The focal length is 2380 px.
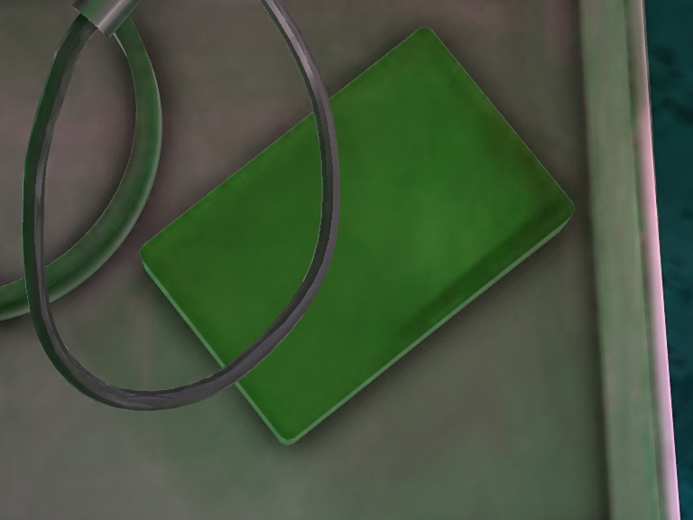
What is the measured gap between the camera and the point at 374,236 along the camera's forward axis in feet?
1.61

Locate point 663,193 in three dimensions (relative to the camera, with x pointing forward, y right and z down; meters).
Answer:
(0.517, 0.069, -0.014)

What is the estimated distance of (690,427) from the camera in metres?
0.51

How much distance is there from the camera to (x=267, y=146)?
0.52 m

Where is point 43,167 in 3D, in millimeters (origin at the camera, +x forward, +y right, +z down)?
(341, -43, -13)

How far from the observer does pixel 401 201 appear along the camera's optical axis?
1.608 feet

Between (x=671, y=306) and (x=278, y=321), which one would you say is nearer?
(x=278, y=321)

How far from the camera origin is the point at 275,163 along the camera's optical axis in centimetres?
49.2

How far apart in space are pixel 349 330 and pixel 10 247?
0.263 ft

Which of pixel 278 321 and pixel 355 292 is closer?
pixel 278 321

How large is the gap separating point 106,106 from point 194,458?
0.08 m

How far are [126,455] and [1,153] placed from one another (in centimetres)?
7.1

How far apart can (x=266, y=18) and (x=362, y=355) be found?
0.08m

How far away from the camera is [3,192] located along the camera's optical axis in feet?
1.69

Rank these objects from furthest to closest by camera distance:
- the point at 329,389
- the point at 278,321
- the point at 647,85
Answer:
the point at 329,389, the point at 647,85, the point at 278,321

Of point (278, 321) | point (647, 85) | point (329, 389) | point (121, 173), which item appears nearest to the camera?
point (278, 321)

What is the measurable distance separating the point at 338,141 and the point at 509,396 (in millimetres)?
67

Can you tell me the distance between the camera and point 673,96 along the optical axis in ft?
1.71

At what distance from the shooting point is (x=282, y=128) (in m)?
0.52

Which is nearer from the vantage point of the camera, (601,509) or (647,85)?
(647,85)

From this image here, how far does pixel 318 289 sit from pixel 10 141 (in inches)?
5.61

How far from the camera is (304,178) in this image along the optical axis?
1.612 ft

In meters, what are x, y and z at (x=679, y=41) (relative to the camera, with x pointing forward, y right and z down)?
(0.522, 0.073, -0.048)
